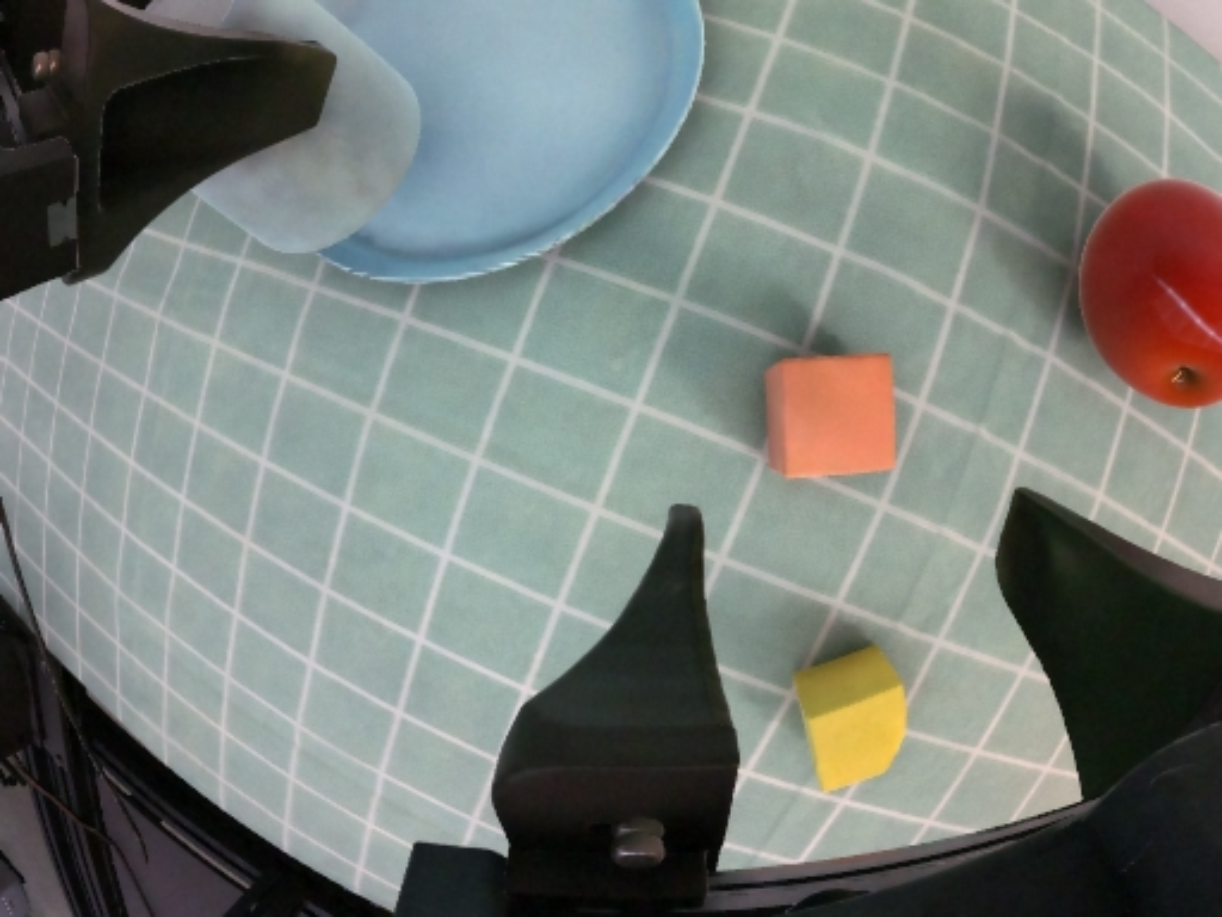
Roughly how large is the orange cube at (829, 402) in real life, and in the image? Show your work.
True size ≈ 3.4 cm
Endpoints: (827, 355), (834, 475)
Apparent size = sqrt((834 - 827)^2 + (475 - 355)^2) = 120 px
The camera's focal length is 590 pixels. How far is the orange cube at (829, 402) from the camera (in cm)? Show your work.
Distance from the camera = focal length * true size / apparent size = 590 * 3.4 / 120 = 16.7 cm
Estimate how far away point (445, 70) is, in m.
0.194
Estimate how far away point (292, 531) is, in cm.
22.4
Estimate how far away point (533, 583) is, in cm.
21.2
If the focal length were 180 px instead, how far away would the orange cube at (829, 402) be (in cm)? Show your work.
Distance from the camera = focal length * true size / apparent size = 180 * 3.4 / 120 = 5.1 cm
